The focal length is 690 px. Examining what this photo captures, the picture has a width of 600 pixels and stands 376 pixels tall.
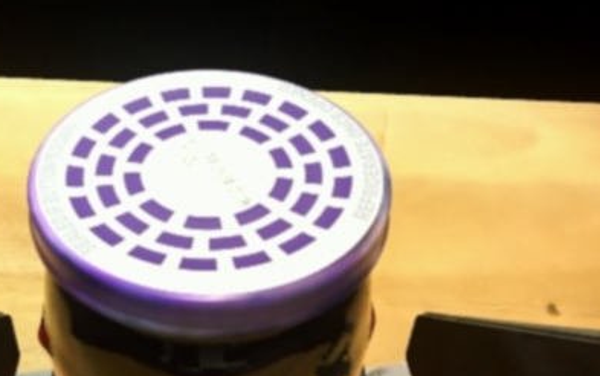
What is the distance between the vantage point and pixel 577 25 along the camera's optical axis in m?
0.672

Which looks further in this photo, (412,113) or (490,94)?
(490,94)

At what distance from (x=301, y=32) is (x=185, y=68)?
5.33 inches

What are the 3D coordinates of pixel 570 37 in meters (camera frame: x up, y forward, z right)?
(0.135, 0.680, 0.242)

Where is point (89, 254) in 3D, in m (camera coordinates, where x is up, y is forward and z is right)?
(-0.010, 0.105, -0.033)

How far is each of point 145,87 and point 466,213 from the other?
21.7 centimetres

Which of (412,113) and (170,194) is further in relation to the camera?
(412,113)

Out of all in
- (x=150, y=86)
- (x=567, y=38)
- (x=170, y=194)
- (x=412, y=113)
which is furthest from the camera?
(x=567, y=38)

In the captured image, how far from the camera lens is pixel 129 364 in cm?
11.4

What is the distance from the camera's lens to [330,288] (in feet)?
0.357

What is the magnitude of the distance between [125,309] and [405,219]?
230 mm

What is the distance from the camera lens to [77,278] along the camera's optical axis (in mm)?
104

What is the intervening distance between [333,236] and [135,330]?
37mm

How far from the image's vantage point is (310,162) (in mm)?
129

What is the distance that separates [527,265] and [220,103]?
20.5 cm

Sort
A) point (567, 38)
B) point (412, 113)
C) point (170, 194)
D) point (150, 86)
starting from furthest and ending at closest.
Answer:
point (567, 38), point (412, 113), point (150, 86), point (170, 194)

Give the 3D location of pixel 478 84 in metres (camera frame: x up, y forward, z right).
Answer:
(0.100, 0.718, 0.172)

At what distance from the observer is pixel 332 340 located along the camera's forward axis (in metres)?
0.123

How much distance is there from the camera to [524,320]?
283mm

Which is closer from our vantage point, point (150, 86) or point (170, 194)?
point (170, 194)

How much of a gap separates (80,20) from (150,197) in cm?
55.8

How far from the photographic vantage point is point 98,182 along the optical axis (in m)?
0.120

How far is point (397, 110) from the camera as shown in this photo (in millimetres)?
385
